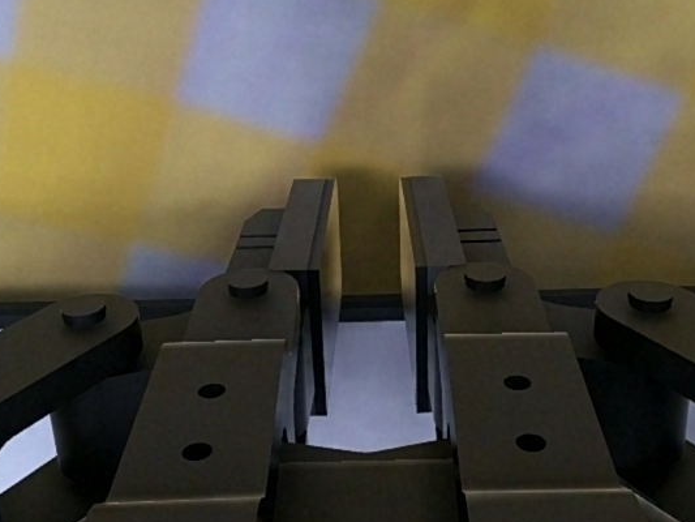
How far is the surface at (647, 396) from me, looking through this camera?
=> I'd estimate 10.9 cm.
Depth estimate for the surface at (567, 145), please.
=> Roughly 16.5 cm from the viewpoint.
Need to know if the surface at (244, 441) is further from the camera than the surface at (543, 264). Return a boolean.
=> false
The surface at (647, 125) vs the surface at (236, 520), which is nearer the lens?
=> The surface at (236, 520) is closer.
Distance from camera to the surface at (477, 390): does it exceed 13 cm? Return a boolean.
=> false
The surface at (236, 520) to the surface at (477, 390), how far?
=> It's about 2.7 cm.
